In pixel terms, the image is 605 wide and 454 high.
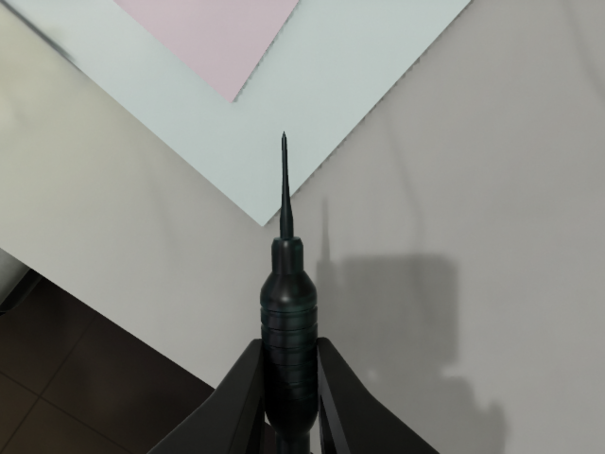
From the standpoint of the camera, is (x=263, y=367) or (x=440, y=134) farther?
(x=440, y=134)

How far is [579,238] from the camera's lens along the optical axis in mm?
175

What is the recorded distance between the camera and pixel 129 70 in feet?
0.50

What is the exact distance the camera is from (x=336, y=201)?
16.8 cm

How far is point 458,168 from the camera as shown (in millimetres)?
167

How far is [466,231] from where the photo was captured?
0.565 ft

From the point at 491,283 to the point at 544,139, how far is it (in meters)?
0.06

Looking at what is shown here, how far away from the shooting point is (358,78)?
0.515ft

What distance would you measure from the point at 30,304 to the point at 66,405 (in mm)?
259

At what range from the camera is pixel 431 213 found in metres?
0.17

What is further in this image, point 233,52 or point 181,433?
point 233,52

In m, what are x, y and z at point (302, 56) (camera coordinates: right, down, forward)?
(0.000, -0.065, 0.155)

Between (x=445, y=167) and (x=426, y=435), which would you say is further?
(x=426, y=435)

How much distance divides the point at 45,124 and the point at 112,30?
0.149 ft

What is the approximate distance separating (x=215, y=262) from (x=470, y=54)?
0.13 metres

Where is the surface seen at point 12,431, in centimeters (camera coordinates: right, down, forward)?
(-69.5, 49.1, 94.5)

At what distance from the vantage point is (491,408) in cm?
18.8
